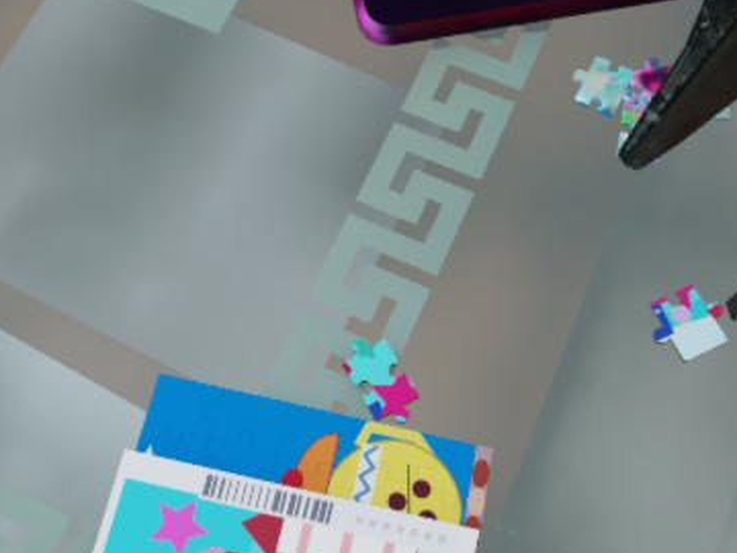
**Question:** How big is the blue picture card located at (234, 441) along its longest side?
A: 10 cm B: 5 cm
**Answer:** A

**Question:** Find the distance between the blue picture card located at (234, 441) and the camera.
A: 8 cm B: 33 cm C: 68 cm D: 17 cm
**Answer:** B

